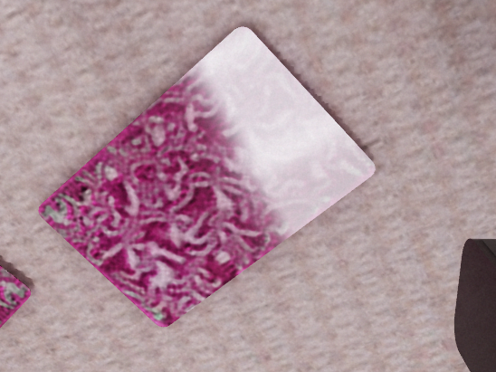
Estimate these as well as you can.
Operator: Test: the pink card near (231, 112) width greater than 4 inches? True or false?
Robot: False
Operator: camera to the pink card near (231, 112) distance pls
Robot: 8.7 inches
